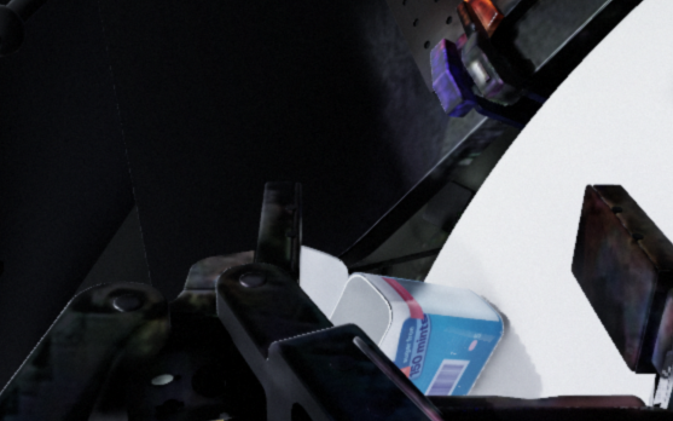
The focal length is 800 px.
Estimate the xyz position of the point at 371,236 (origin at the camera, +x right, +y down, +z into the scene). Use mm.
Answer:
(29, 21, 654)

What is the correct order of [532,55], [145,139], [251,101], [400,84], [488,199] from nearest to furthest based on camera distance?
[488,199]
[532,55]
[400,84]
[251,101]
[145,139]

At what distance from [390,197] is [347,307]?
9.33 inches

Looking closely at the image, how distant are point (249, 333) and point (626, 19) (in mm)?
345

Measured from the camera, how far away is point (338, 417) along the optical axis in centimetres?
8.6

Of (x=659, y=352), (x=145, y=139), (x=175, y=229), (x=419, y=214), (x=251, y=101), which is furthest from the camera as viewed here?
(x=419, y=214)

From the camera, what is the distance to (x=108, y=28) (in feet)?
3.79

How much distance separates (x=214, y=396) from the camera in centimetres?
11.8

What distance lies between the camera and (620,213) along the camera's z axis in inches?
5.94

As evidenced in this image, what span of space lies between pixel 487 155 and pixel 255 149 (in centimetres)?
112.7

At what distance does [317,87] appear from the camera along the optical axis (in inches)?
28.98

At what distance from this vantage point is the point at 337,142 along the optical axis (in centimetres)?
69.9

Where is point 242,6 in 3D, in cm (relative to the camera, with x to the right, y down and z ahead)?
(-10.2, -21.9, 86.7)

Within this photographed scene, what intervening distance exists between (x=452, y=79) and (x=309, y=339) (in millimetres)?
443

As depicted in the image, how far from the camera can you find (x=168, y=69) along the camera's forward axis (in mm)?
982

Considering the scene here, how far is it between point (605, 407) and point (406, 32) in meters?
0.56

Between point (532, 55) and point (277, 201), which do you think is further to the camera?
point (532, 55)

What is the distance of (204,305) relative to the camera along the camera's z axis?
123 millimetres

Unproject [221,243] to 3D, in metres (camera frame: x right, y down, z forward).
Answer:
(-0.118, 0.034, 0.820)

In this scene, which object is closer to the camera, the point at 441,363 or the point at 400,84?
the point at 441,363

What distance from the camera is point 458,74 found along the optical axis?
53.3cm

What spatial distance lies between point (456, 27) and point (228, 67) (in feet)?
1.13

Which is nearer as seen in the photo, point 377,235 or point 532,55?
point 532,55
